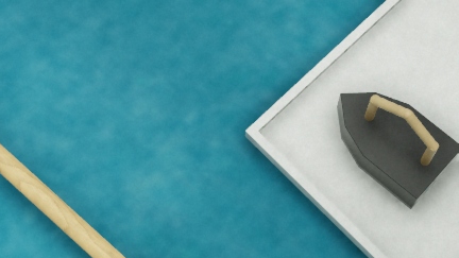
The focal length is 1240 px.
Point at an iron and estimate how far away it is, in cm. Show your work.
Position in the image: (385, 134)
Edges: (339, 98), (437, 178)
Span in pixels = sqrt((437 - 339)**2 + (178 - 98)**2) = 127 px
True span ~ 5.4 cm
Distance from the camera = focal length * true span / span in pixels = 1240 * 5.4 / 127 = 52.7 cm
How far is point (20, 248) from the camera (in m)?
0.550
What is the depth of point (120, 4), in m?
0.569
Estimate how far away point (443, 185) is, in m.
0.535
